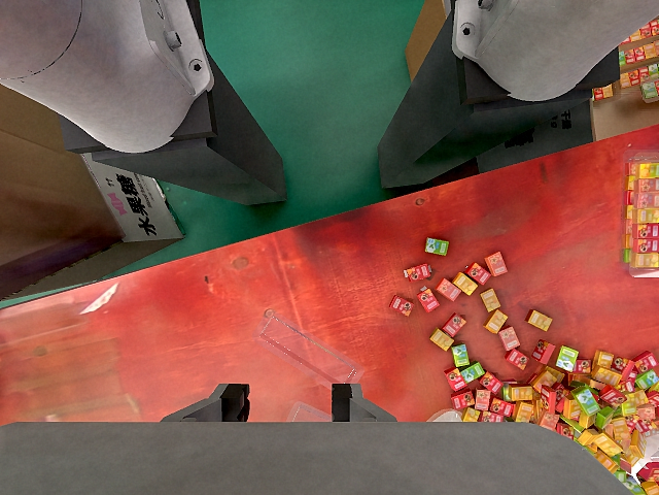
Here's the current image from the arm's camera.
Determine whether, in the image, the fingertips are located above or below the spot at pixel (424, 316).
below
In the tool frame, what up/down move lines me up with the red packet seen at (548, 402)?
down: 10.8 cm
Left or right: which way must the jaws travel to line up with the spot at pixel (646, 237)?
right
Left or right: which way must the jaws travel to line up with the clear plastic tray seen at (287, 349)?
left
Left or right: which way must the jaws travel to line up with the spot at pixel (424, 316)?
right
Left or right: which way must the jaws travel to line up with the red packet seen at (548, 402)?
right
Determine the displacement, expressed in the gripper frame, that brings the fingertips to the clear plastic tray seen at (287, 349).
left: 3.2 cm, then down: 5.7 cm, then forward: 21.9 cm
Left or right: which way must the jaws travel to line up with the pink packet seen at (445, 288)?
right
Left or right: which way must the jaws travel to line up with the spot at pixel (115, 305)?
left
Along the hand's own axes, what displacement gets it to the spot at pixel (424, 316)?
right: 13.6 cm, then down: 1.6 cm, then forward: 21.8 cm
